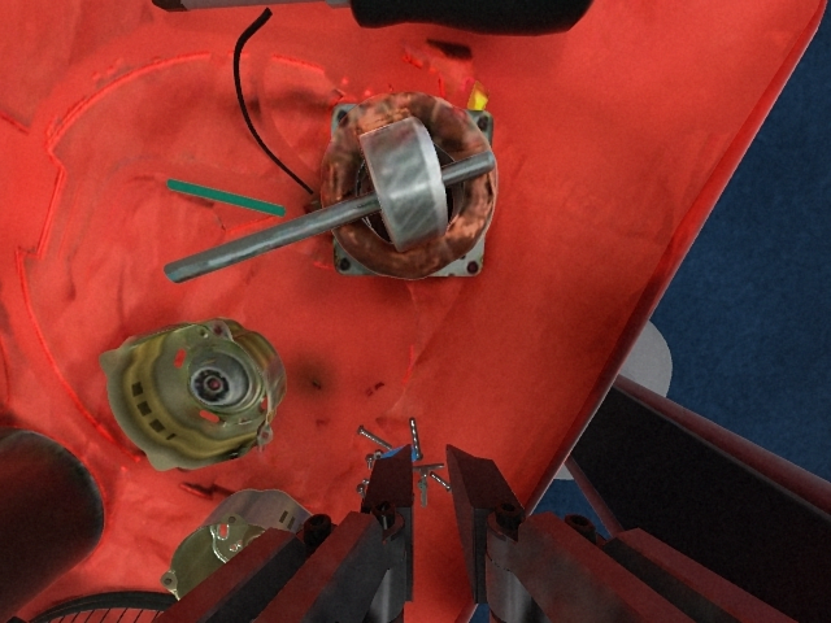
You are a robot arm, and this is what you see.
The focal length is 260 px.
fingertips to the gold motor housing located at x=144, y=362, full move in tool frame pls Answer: 6.3 in left, 1.6 in up and 0.9 in forward
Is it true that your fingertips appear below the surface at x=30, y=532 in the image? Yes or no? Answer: no
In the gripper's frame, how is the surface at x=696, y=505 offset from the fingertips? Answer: 11.8 in right, 4.7 in down and 7.2 in forward
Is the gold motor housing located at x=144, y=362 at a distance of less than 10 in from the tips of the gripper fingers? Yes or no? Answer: yes
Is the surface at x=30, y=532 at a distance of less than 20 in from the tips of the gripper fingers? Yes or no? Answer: yes
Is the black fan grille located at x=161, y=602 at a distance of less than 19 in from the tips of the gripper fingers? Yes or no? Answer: yes
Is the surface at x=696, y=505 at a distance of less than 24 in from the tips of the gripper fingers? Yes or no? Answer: yes
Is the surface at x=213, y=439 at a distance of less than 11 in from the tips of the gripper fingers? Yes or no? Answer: yes
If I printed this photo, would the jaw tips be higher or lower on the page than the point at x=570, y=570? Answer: higher
